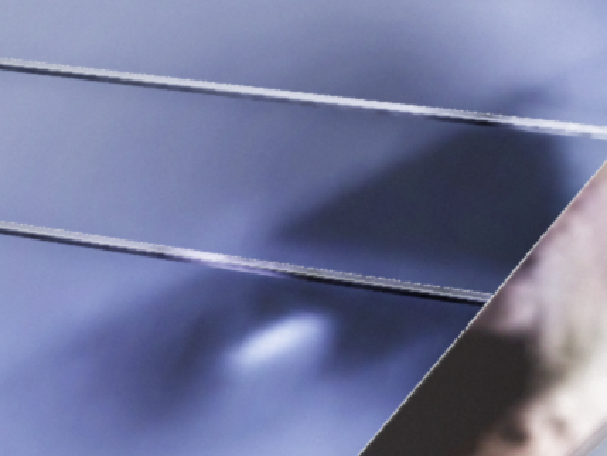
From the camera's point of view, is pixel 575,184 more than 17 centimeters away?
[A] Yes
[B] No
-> A
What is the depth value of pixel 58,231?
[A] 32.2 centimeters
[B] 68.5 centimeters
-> A
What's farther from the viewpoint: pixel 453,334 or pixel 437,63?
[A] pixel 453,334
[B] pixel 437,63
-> B
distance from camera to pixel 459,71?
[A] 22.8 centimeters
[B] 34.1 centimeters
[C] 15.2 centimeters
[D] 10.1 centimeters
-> B
